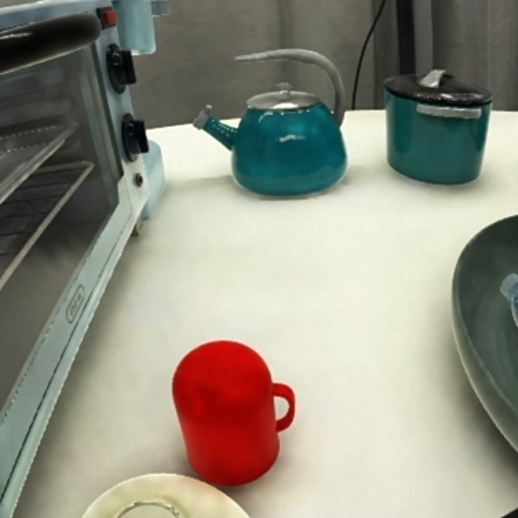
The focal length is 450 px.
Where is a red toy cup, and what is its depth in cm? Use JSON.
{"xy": [205, 391], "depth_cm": 16.2}
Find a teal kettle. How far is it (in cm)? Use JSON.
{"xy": [309, 134], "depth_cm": 38.3}
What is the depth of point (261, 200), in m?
0.409
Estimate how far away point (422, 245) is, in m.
0.317
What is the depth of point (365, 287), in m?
0.288
